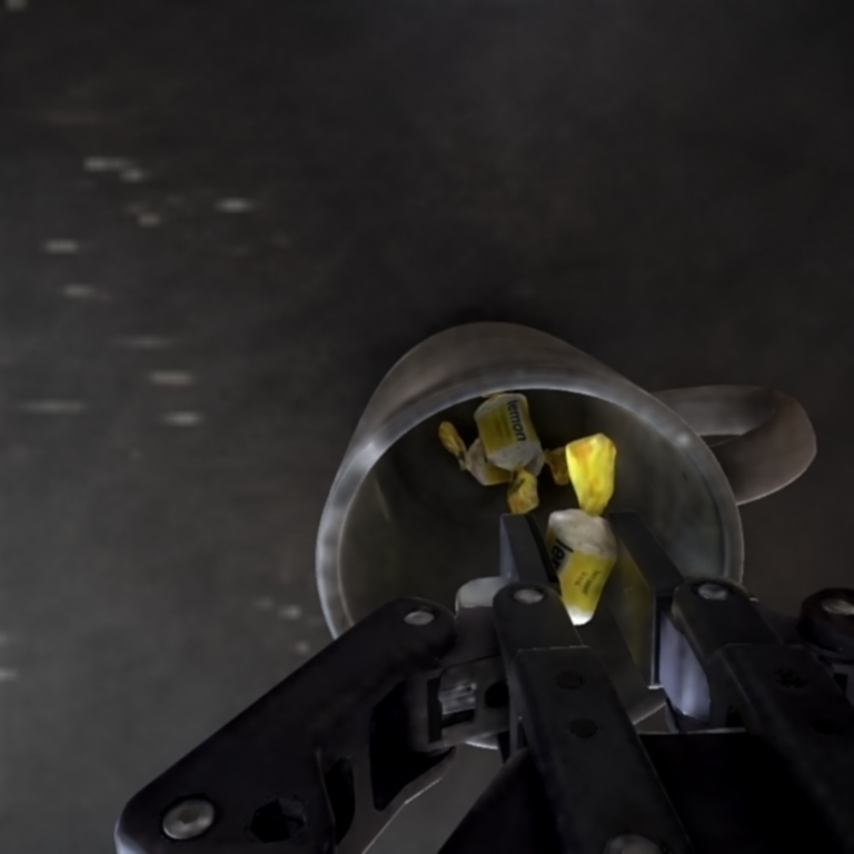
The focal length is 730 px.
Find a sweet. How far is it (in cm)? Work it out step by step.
Pixel: (584, 567)
Endpoints: (579, 439), (581, 623)
Size in the image = sqrt((581 - 579)**2 + (623 - 439)**2) = 184 px
True size ~ 4.0 cm
Depth = focal length * true size / size in the image = 730 * 4.0 / 184 = 15.9 cm
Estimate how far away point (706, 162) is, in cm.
23.4
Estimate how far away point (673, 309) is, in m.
0.248
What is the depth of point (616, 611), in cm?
15.9
